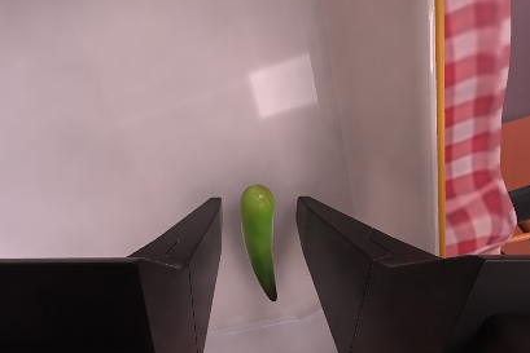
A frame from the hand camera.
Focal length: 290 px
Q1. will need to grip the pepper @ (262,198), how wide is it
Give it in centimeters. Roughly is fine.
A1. 1

